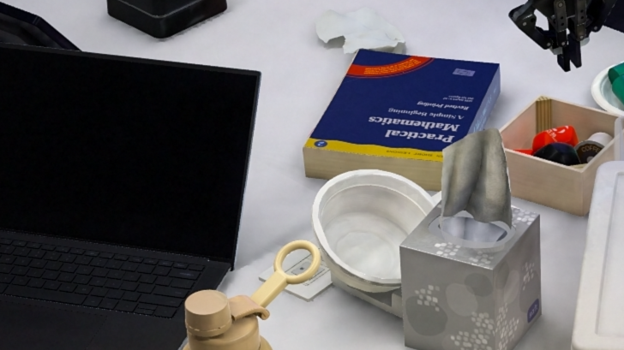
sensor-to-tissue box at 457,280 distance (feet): 8
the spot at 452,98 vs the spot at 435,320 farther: spot at 452,98
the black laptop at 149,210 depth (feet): 9
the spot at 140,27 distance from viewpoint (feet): 10
